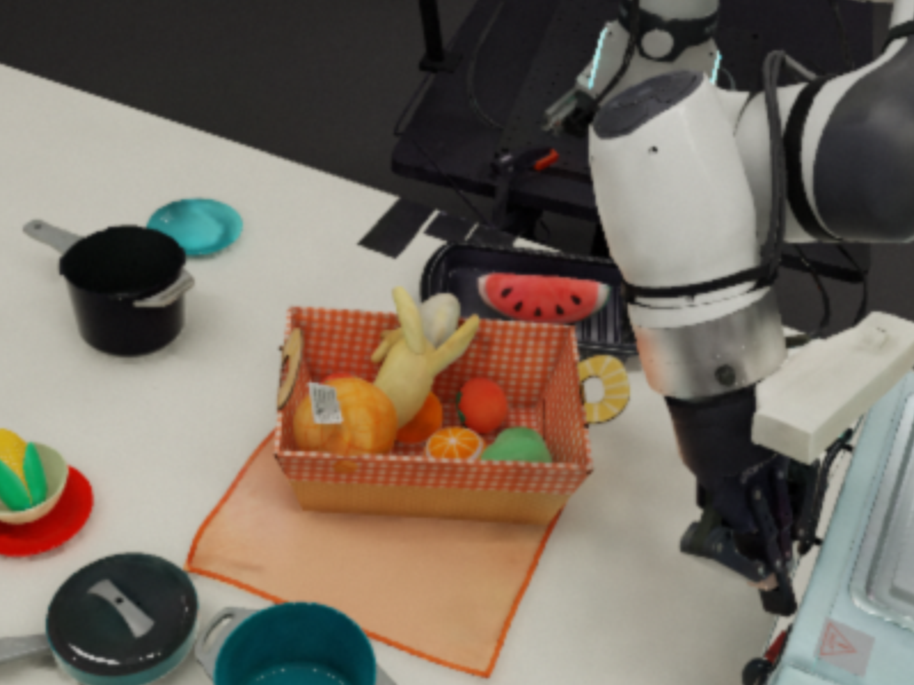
- width across the orange fruit at pixel (344, 431): 8.4 cm.
- true distance the orange cloth at pixel (278, 553) to the black pot at pixel (138, 305): 27.8 cm.
- true distance the orange fruit at pixel (344, 431) to the toy corn at pixel (12, 473): 27.8 cm.
- the toy corn camera distance: 92.5 cm.
